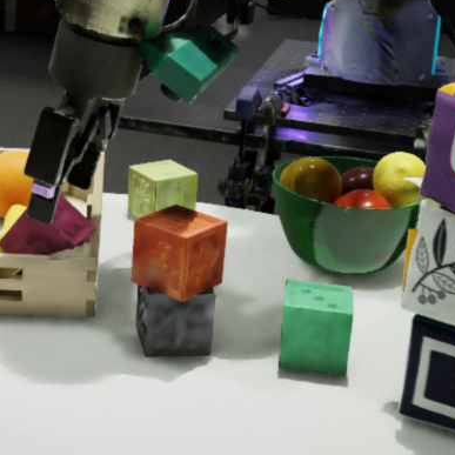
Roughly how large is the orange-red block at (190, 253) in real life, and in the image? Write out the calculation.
Physical size ≈ 7.3 cm
Edges: (133, 248), (224, 257)
Size in pixels = √((224 − 133)² + (257 − 248)²) = 91 px
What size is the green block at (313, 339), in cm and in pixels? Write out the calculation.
Physical size ≈ 7.4 cm
Edges: (310, 372), (321, 283)
Size in pixels = √((321 − 310)² + (372 − 283)²) = 90 px
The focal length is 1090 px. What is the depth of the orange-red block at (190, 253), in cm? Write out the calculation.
Depth = focal length × physical size ÷ size in pixels = 1090 × 7.3 ÷ 91 = 87.4 cm
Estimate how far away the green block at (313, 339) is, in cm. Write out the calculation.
Depth = focal length × physical size ÷ size in pixels = 1090 × 7.4 ÷ 90 = 89.6 cm
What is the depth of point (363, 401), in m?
0.82
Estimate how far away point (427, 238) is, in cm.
75.2
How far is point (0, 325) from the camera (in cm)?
90.9
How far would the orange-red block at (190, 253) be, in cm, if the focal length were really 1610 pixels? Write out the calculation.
Depth = focal length × physical size ÷ size in pixels = 1610 × 7.3 ÷ 91 = 129.2 cm
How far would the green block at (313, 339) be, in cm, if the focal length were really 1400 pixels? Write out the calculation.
Depth = focal length × physical size ÷ size in pixels = 1400 × 7.4 ÷ 90 = 115.1 cm
